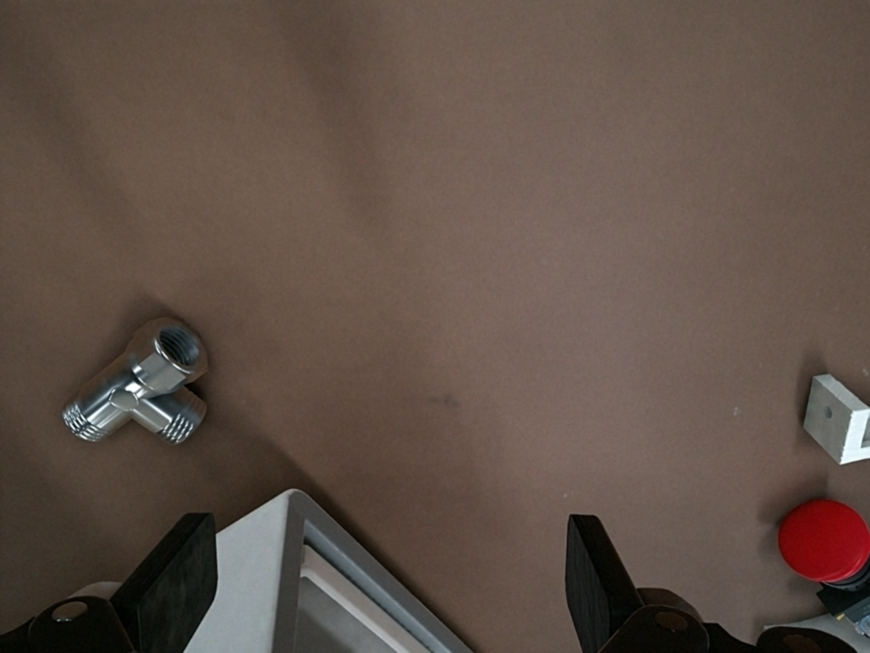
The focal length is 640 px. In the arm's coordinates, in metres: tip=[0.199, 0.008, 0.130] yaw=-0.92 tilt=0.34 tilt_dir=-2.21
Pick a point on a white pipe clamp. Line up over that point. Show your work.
White pipe clamp: at (836, 423)
Spot straight below the gripper: (387, 331)
Offset right in the image ≈ 0.188 m
Offset up in the image ≈ -0.041 m
Image right, in the arm's axes = (cos(yaw), sin(yaw)) = (cos(-0.92), sin(-0.92)) = (0.606, -0.796)
Image up, in the arm's axes = (-sin(yaw), cos(yaw)) = (0.796, 0.606)
Move = offset right · image right + offset up · image up = 0.188 · (0.606, -0.796) + (-0.041) · (0.796, 0.606) = (0.081, -0.174) m
Target = tip + move = (0.199, 0.008) + (0.081, -0.174) = (0.280, -0.166) m
Distance to move = √(0.081² + (-0.174)²) = 0.192 m
Lined up before moving (within 0.02 m)? 0.192 ≥ 0.02, so no
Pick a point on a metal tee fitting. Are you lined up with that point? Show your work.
Metal tee fitting: at (155, 345)
Spot straight below the gripper: (387, 331)
Offset right in the image ≈ -0.081 m
Offset up in the image ≈ 0.010 m (measured in the arm's xy plane; from this camera angle, the point appears below the landing spot)
Image right, in the arm's axes = (cos(yaw), sin(yaw)) = (cos(-0.92), sin(-0.92)) = (0.606, -0.796)
Image up, in the arm's axes = (-sin(yaw), cos(yaw)) = (0.796, 0.606)
Move = offset right · image right + offset up · image up = -0.081 · (0.606, -0.796) + 0.010 · (0.796, 0.606) = (-0.041, 0.071) m
Target = tip + move = (0.199, 0.008) + (-0.041, 0.071) = (0.158, 0.079) m
Distance to move = √((-0.041)² + 0.071²) = 0.082 m
Lined up (within 0.02 m)? 0.082 ≥ 0.02, so no
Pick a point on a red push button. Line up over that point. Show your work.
Red push button: at (838, 536)
Spot straight below the gripper: (387, 331)
Offset right in the image ≈ 0.204 m
Offset up in the image ≈ -0.102 m
Image right, in the arm's axes = (cos(yaw), sin(yaw)) = (cos(-0.92), sin(-0.92)) = (0.606, -0.796)
Image up, in the arm's axes = (-sin(yaw), cos(yaw)) = (0.796, 0.606)
Move = offset right · image right + offset up · image up = 0.204 · (0.606, -0.796) + (-0.102) · (0.796, 0.606) = (0.042, -0.224) m
Target = tip + move = (0.199, 0.008) + (0.042, -0.224) = (0.241, -0.216) m
Distance to move = √(0.042² + (-0.224)²) = 0.228 m
Lined up before moving (within 0.02 m)? 0.228 ≥ 0.02, so no
